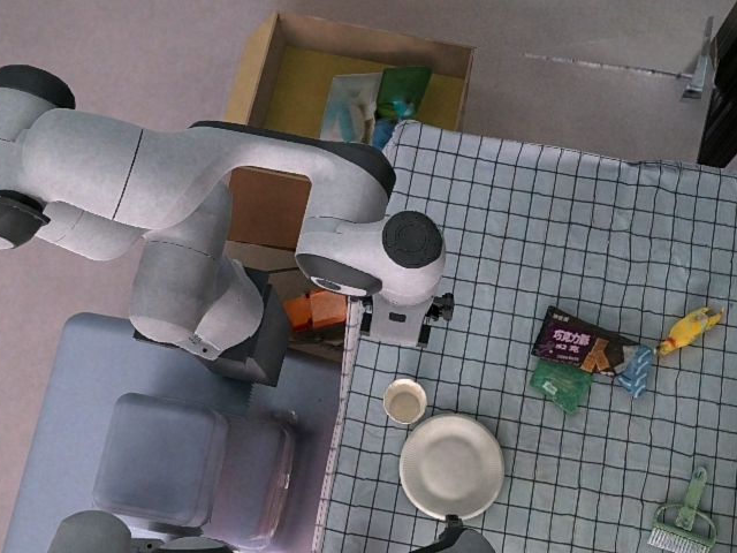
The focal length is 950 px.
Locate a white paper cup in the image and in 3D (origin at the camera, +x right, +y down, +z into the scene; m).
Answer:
(397, 400), at (0.052, 0.217, 1.669)

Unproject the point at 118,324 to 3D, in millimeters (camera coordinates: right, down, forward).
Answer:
(-545, 104, 2084)

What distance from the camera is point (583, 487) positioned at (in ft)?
5.32

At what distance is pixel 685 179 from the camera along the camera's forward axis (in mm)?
1766

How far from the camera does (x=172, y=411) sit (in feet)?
5.46

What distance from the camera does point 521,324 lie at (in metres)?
1.70

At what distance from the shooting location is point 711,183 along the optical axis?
5.780ft

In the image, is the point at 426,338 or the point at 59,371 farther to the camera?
the point at 59,371

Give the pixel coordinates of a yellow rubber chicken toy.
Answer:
(692, 331)

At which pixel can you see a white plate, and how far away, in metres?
(432,470), 1.634 metres

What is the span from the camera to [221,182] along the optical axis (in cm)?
139.2

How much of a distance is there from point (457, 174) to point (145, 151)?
854 mm

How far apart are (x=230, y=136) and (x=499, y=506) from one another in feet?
2.79

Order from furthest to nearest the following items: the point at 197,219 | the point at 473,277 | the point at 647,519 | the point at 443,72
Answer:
the point at 443,72, the point at 473,277, the point at 647,519, the point at 197,219

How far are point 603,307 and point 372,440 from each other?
0.48m

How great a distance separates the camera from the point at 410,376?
168.3 cm

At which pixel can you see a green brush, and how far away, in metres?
[697,486], 1.607 metres

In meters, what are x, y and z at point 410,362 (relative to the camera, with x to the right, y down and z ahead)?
(0.075, 0.152, 1.690)

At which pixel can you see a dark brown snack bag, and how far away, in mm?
[632, 361], 1644 mm

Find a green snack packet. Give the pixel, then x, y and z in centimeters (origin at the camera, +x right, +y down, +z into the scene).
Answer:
[568, 393], at (34.7, 20.3, 164.5)

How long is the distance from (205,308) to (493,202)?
63.9 centimetres

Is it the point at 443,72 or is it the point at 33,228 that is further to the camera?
the point at 443,72

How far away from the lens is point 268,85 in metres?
2.27
